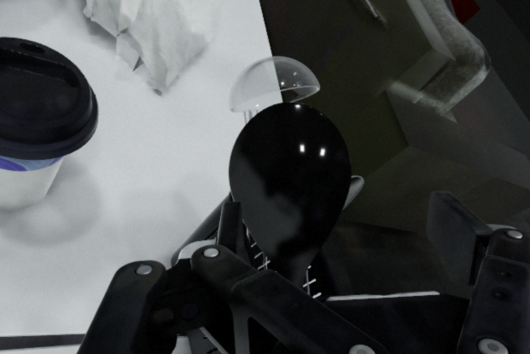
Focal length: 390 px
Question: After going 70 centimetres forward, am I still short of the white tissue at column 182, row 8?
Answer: No.

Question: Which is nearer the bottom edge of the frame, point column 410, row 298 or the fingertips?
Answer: Point column 410, row 298 is nearer the bottom of the frame than the fingertips.

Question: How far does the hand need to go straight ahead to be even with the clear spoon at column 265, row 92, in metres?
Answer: About 0.051 metres along the axis.

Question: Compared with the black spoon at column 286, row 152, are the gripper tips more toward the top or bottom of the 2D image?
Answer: The gripper tips are closer to the bottom edge than the black spoon at column 286, row 152.

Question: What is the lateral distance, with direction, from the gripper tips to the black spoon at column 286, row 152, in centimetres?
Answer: Maybe 1.9 centimetres left.

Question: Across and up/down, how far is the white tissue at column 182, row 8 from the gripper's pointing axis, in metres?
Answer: Go 0.125 metres left and 0.090 metres up.

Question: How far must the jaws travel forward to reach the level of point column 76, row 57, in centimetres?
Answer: Point column 76, row 57 is 25.5 centimetres ahead.

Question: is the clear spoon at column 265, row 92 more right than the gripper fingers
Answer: No.

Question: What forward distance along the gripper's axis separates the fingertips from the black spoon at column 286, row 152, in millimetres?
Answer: About 7 millimetres, forward only.

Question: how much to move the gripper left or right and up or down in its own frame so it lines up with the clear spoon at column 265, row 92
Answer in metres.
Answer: It's 0.027 metres left and 0.041 metres up in the gripper's frame.

